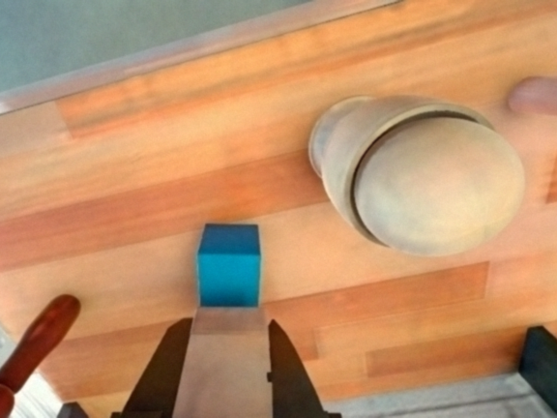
please estimate depth for the wooden egg near [464, 196]
(in mm)
Answer:
It's 69 mm away.
Work out which of pixel [149, 82] and pixel [151, 281] is closer to the camera.
Answer:
Going with pixel [149, 82].
Which has more distance from the camera: the dark red wooden skittle near [41, 345] or pixel [205, 16]?
Answer:
Probably pixel [205, 16].
